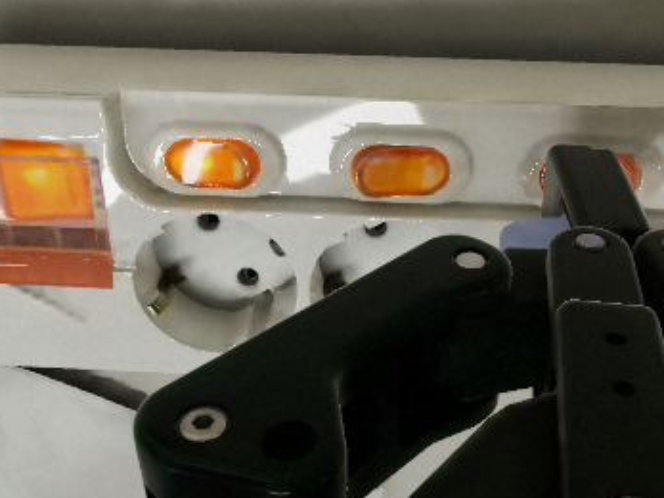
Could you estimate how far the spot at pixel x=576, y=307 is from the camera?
102 millimeters from the camera.
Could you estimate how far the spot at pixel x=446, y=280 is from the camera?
115 millimeters from the camera.
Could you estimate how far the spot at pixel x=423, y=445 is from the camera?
122 millimeters from the camera.
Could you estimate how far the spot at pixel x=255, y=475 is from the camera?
85 millimeters from the camera.
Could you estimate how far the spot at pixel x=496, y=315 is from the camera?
119 millimeters from the camera.
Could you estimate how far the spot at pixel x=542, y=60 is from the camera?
205 millimeters from the camera.
